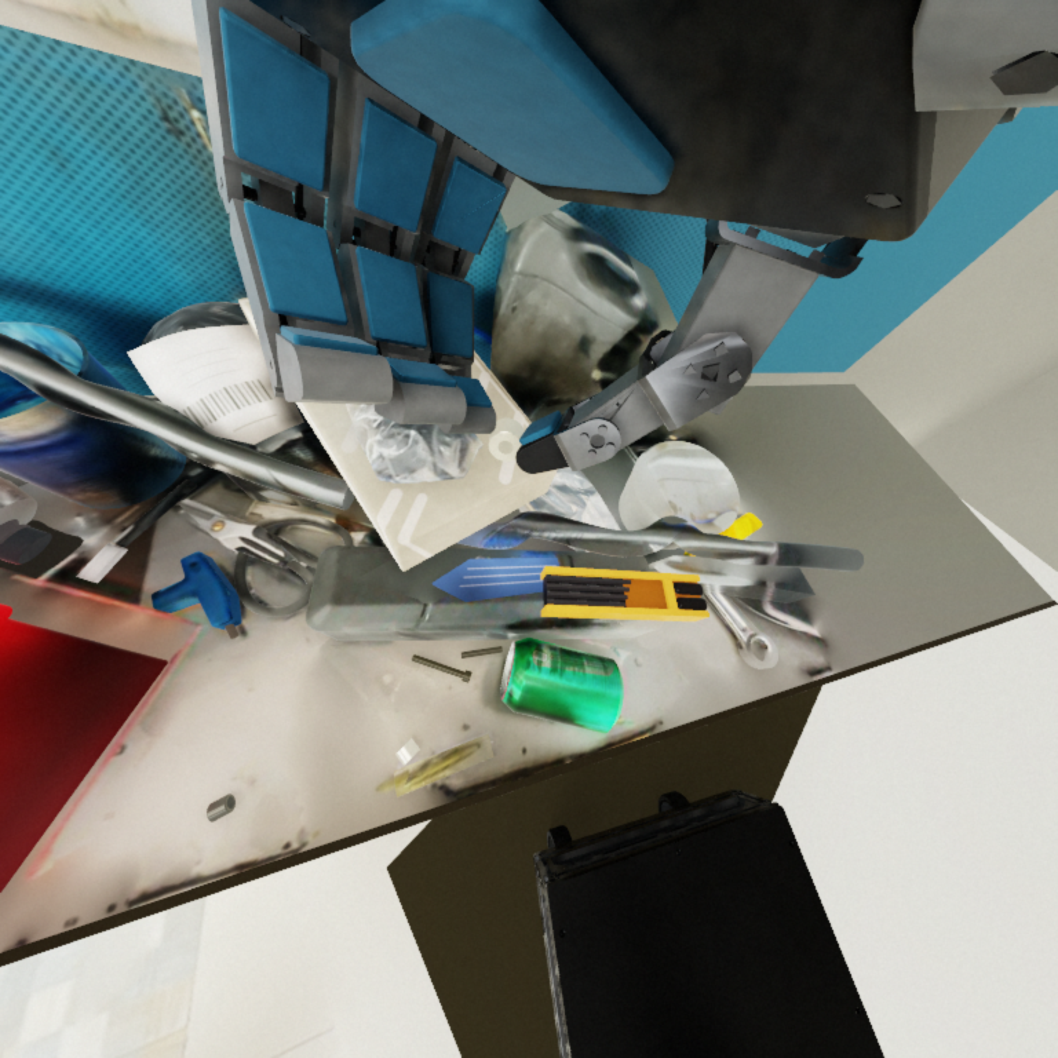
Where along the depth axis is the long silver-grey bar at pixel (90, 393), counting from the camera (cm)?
about 22.9 centimeters

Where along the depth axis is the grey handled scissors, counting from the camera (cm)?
about 31.9 centimeters

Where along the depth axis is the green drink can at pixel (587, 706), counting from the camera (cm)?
about 26.2 centimeters

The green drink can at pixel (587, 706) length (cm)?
about 10.8 centimeters

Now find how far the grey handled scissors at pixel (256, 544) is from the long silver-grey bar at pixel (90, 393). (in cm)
about 15.0 centimeters

